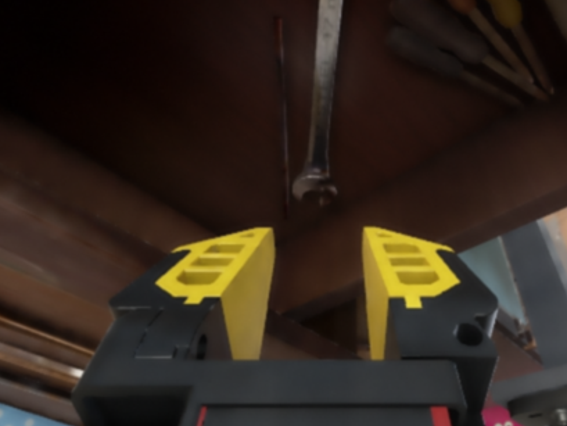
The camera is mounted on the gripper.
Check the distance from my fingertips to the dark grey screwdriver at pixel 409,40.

5.9 in

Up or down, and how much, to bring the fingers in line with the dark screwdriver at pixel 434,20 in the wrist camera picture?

up 2.3 in

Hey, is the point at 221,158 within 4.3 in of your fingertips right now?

no

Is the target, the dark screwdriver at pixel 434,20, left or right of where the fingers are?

right

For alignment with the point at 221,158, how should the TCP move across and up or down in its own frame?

left 3.5 in, down 2.3 in

